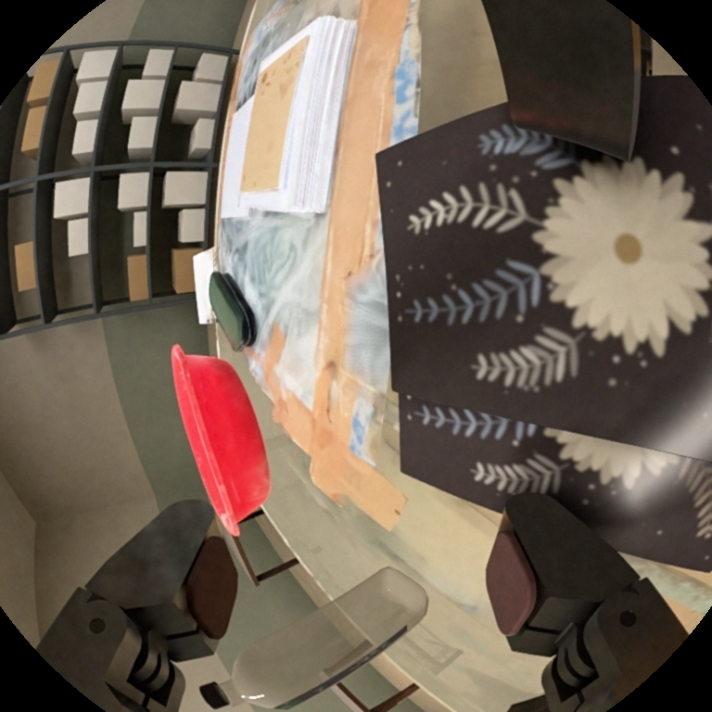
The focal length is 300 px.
Work out how far the green rounded block at (220, 298) is from the camera's viewpoint. Use inches. Tell me briefly. -> The green rounded block at (220, 298) sits about 18.1 inches away.
Work out how far the red basin at (213, 400) is from the camera's viewpoint. Use inches. Tell me briefly. -> The red basin at (213, 400) sits about 17.7 inches away.
Work out how far the spot at pixel (513, 328) is from the camera's viewpoint. Use inches. Tell me briefly. -> The spot at pixel (513, 328) sits about 3.7 inches away.
